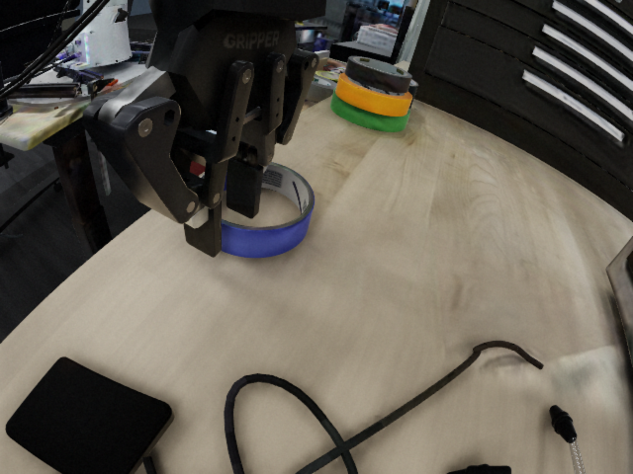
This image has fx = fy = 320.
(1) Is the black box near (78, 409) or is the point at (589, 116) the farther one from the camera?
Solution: point at (589, 116)
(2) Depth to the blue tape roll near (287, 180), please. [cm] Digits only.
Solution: 24.7
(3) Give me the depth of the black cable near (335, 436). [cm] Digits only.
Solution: 12.6
